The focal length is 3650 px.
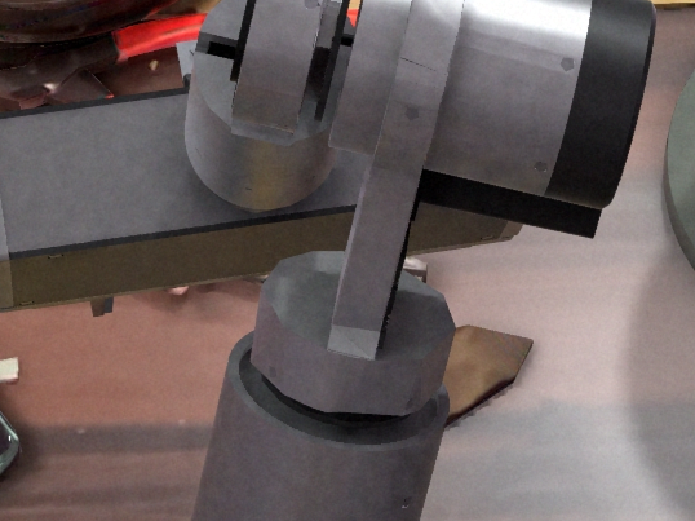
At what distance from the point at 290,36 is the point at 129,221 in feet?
0.534

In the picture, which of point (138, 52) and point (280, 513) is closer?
point (280, 513)

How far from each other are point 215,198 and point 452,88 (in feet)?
0.547

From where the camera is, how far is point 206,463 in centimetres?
96.9

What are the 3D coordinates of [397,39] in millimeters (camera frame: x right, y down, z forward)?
(12, -53, 881)

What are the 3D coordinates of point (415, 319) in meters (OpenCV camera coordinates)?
(0.018, 0.015, 0.946)

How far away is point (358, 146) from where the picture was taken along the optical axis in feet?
2.951

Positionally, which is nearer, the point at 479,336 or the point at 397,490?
the point at 397,490

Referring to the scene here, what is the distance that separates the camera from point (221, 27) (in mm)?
941

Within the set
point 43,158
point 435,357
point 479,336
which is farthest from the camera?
point 479,336

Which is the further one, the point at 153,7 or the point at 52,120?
the point at 153,7

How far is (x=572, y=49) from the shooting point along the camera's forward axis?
2.899 feet

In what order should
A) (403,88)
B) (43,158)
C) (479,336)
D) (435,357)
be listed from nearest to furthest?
(403,88)
(435,357)
(43,158)
(479,336)

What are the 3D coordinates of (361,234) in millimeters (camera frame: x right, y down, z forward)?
(3, -6, 913)

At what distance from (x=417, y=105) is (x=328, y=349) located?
0.253ft

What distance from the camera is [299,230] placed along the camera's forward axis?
1.051 meters

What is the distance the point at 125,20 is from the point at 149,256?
0.364 meters

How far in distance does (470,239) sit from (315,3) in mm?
235

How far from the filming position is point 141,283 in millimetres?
1091

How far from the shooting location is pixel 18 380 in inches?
53.68

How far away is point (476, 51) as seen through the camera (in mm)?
882

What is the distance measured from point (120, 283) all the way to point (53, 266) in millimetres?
44

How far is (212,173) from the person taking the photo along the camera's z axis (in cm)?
99.5
